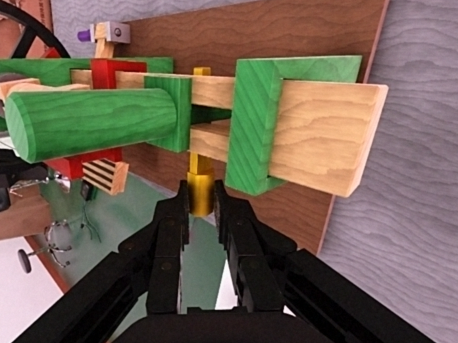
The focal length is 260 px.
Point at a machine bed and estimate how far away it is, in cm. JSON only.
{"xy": [336, 119], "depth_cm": 7.8}
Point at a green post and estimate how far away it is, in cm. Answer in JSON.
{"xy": [139, 119], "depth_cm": 9.9}
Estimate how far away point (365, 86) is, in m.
0.072
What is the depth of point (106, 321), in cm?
9.3
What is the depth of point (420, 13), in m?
0.137
